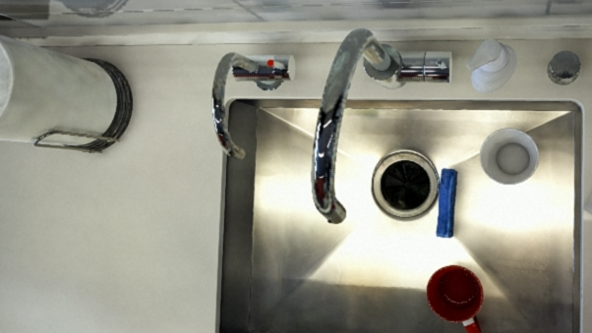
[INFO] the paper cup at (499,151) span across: 8.9 centimetres
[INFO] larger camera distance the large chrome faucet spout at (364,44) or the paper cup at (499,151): the paper cup
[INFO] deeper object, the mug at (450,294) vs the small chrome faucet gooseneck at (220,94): the mug
